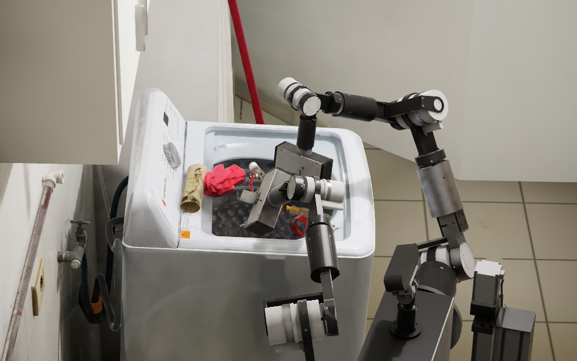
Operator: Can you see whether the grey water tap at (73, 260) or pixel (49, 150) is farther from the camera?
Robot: the grey water tap at (73, 260)
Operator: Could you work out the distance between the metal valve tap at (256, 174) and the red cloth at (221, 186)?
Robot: 0.11 meters
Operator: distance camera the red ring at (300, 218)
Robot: 4.29 meters
